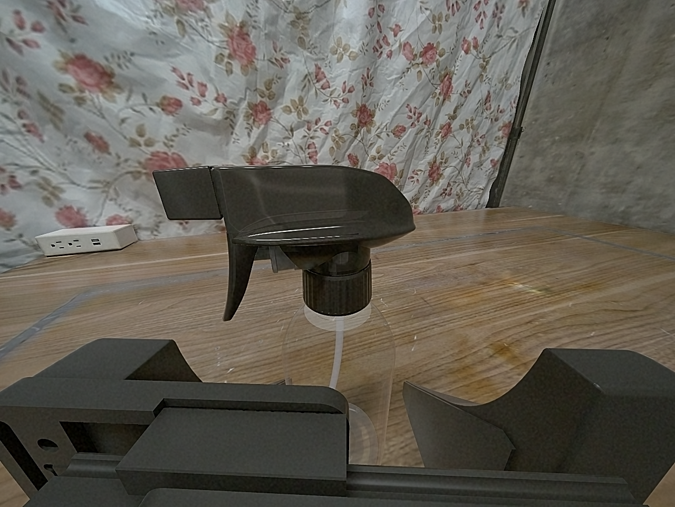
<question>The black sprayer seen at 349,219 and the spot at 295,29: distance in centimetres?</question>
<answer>65.3</answer>
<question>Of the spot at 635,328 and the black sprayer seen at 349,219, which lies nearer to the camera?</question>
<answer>black sprayer seen at 349,219</answer>
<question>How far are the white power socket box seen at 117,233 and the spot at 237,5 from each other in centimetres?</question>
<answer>55.5</answer>
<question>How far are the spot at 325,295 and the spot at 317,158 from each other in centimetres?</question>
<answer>60.0</answer>
